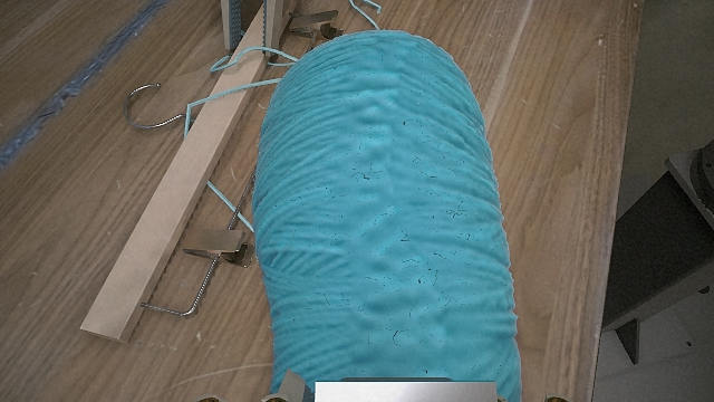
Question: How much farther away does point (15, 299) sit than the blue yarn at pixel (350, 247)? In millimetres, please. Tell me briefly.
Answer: 155 mm, approximately.

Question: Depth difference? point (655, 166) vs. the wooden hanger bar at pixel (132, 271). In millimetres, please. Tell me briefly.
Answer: About 1003 mm.

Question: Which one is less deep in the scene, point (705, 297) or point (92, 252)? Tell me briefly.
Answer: Point (92, 252) is the nearer one.

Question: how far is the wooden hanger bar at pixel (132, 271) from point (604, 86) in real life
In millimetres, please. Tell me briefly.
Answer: Straight line: 416 mm.

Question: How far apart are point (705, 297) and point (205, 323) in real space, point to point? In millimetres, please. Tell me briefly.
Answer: Roughly 997 mm.

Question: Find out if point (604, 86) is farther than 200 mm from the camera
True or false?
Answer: True.

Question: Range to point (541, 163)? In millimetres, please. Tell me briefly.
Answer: Its depth is about 364 mm.

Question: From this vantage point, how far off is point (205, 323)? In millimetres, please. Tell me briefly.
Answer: I'd say 297 mm.

